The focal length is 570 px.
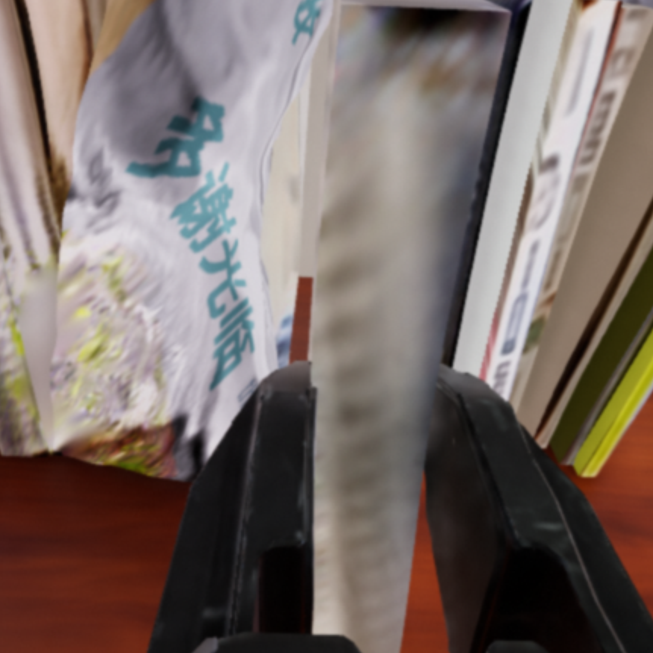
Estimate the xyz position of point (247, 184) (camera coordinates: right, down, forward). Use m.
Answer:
(-0.029, -0.053, 0.208)

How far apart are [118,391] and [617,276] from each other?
0.240 m

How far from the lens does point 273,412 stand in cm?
7.6

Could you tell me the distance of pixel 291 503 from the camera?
62mm

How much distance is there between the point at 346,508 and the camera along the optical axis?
0.104 m

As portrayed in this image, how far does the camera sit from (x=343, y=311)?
8.0cm

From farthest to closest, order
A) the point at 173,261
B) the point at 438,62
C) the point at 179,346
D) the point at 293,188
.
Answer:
the point at 293,188 > the point at 179,346 > the point at 173,261 > the point at 438,62

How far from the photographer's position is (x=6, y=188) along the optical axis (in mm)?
219

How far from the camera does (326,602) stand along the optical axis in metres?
0.119

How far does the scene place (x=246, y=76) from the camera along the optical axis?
17.8 centimetres

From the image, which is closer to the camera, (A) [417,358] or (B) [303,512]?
(B) [303,512]

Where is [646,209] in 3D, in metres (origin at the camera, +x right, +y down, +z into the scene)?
(0.144, -0.053, 0.254)

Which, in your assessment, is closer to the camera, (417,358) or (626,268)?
(417,358)

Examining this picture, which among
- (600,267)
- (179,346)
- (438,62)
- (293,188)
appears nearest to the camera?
(438,62)

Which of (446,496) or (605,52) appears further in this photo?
(605,52)

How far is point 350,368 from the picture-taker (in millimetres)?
86

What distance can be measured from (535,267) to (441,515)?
201 mm

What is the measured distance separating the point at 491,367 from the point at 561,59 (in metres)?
0.146

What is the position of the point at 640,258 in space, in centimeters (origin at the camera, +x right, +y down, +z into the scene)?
(14.8, -3.2, 26.8)

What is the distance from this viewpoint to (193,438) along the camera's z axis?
0.890 feet

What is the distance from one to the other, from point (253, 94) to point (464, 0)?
128mm

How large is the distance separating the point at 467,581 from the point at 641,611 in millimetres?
19

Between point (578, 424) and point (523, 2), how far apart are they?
21.3 cm
